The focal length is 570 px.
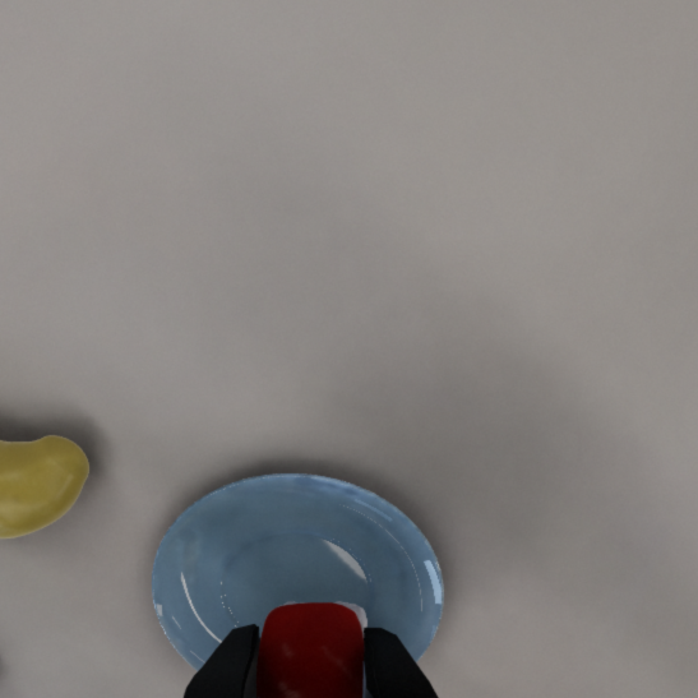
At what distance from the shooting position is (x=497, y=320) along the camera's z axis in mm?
172

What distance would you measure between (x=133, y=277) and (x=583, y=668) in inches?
8.62

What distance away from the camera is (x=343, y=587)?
0.589 feet

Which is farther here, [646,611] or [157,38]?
[646,611]

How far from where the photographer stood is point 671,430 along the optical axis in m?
0.179

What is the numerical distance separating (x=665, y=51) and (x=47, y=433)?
25.1 cm

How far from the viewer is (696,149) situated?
0.545 feet

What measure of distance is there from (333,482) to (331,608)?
0.124 ft

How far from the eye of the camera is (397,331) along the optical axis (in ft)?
0.561

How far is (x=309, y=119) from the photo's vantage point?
162mm

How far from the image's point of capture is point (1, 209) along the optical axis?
16.2 centimetres

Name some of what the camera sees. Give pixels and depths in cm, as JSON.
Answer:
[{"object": "yellow banana", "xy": [26, 499], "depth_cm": 14.5}]

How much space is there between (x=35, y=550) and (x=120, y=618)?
39mm

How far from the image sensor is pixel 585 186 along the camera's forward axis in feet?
0.547

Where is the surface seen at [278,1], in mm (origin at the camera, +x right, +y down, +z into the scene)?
(-22, -109, 156)

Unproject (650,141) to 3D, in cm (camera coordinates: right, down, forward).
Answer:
(10.3, -6.6, 16.5)
